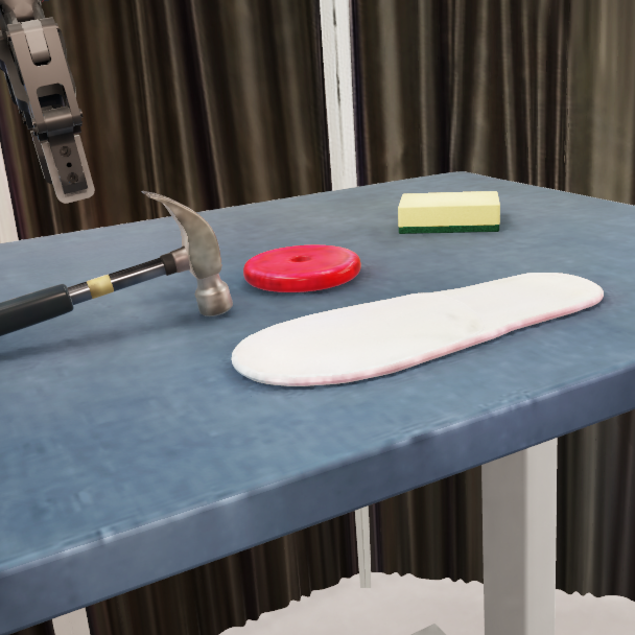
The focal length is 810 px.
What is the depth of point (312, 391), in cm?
45.0
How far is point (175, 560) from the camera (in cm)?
34.6
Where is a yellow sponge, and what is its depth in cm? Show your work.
Pixel: (425, 213)
Edges: (398, 213), (500, 211)
Size in the image = √((500 - 398)² + (213 - 211)²) = 102 px
Actual size ≈ 9.7 cm
Distance = focal length · actual size / size in the image = 810 · 9.7 / 102 = 77.0 cm
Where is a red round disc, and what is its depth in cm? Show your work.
Pixel: (309, 272)
Edges: (243, 268), (360, 268)
Size in the image = 360 - 243 = 117 px
Actual size ≈ 9.4 cm
Distance = focal length · actual size / size in the image = 810 · 9.4 / 117 = 65.1 cm
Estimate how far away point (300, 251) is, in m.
0.683
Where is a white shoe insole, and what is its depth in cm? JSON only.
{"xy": [366, 337], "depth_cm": 48.9}
